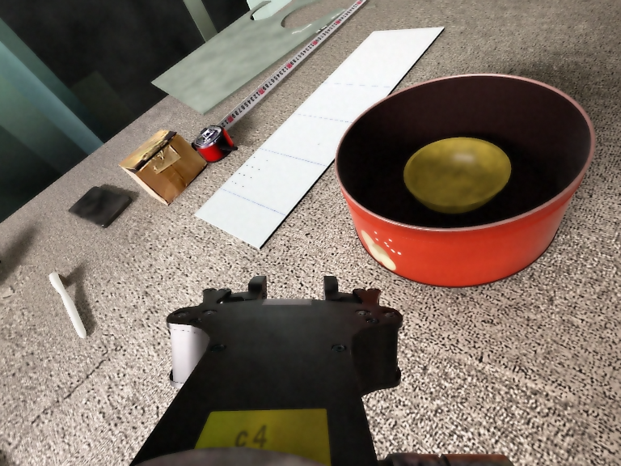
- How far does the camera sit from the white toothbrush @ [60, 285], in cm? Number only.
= 47.2
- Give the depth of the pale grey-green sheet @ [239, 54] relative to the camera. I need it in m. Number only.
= 0.858
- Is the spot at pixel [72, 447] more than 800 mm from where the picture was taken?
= no
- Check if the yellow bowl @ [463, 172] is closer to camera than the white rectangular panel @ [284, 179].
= yes
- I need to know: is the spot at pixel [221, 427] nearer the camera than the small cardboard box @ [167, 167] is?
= yes
